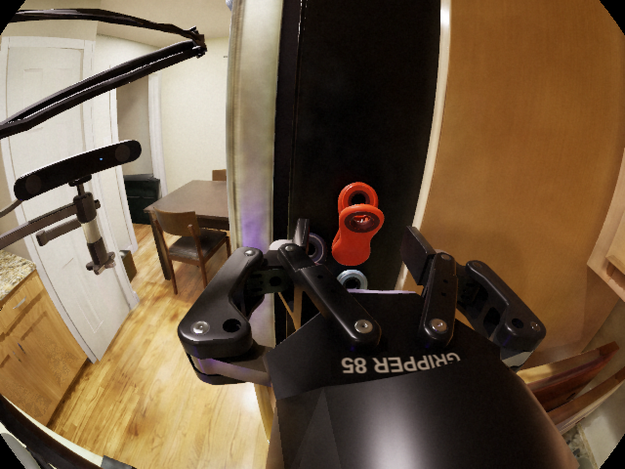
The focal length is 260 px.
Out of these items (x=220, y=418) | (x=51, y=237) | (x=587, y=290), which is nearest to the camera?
(x=587, y=290)

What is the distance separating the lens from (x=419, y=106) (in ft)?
0.57

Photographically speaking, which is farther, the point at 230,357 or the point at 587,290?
the point at 587,290

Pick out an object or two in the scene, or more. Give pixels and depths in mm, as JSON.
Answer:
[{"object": "fridge", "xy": [246, 134], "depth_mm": 193}, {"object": "chair", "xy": [202, 245], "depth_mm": 1927}, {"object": "red clip", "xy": [356, 229], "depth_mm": 189}]

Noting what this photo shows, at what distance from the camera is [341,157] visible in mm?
197

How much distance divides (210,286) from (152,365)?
1841 mm

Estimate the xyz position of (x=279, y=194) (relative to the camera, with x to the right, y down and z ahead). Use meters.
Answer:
(-0.029, -0.035, 0.220)

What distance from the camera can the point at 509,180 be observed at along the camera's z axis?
6.97 inches

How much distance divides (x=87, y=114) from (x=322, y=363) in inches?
75.53

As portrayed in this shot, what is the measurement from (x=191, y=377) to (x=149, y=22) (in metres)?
1.77

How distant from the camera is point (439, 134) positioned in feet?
0.55

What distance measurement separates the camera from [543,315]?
0.26 metres

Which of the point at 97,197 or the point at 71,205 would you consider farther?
the point at 97,197

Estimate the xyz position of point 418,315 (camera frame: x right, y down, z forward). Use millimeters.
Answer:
(38, 29, 84)

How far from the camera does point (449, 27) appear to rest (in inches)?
4.96

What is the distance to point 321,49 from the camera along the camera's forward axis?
15.7cm

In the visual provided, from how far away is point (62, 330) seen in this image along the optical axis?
94.8 cm

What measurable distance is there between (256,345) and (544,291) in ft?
1.20
